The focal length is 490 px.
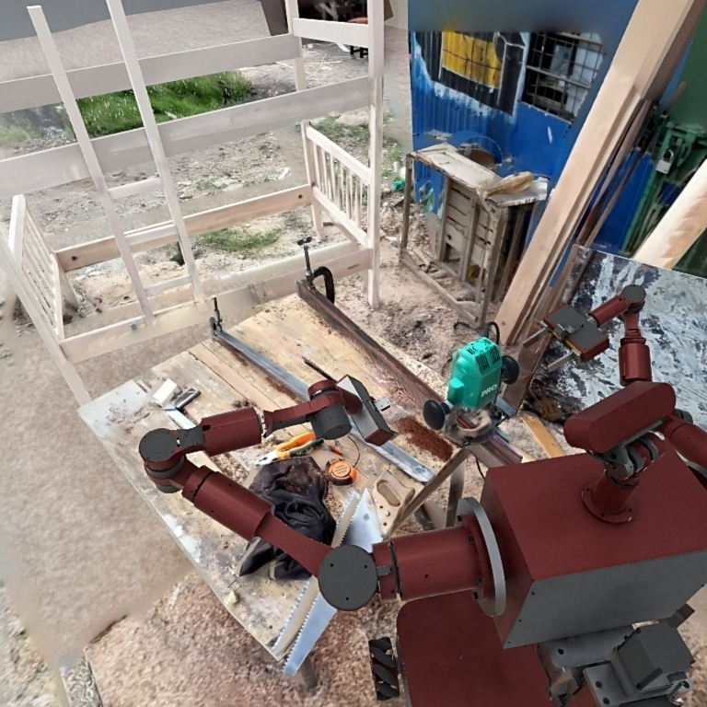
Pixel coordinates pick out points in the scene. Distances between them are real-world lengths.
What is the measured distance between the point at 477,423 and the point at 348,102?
1.81m

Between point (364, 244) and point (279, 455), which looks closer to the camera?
point (279, 455)

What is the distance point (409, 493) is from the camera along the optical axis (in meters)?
1.22

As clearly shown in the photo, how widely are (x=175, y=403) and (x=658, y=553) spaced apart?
4.228ft

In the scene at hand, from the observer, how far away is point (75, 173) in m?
2.03

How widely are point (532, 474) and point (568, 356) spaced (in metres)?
0.58

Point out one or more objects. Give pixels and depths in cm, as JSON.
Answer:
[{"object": "long brown beam", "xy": [419, 392], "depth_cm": 143.1}, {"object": "pliers", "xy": [291, 453], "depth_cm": 135.0}, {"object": "hand saw", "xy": [376, 523], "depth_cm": 118.8}, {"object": "orange tape measure", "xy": [339, 472], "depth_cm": 127.5}, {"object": "grey metal bar", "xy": [270, 366], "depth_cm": 159.8}, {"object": "green plunge router", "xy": [472, 381], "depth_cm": 115.7}]

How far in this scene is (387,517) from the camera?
1.18 meters

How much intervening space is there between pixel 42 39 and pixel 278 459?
1675 mm

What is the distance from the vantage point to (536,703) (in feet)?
4.47

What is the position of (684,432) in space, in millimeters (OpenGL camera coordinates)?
(734, -175, -1094)

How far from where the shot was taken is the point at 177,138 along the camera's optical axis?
7.017ft

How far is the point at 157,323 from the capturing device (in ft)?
8.57

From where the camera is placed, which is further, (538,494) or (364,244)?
(364,244)

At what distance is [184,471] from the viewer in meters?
0.89

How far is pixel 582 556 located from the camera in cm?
67.4

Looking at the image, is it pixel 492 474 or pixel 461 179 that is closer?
pixel 492 474

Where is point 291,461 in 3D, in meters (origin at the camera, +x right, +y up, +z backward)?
(-0.167, -0.291, -1.329)
